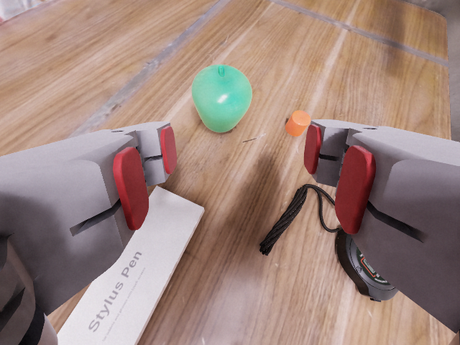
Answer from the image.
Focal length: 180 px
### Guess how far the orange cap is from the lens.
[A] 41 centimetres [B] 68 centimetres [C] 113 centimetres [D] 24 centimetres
[D]

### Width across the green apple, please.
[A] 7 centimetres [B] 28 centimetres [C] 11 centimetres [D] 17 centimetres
[A]

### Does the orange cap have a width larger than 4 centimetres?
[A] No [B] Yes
[A]

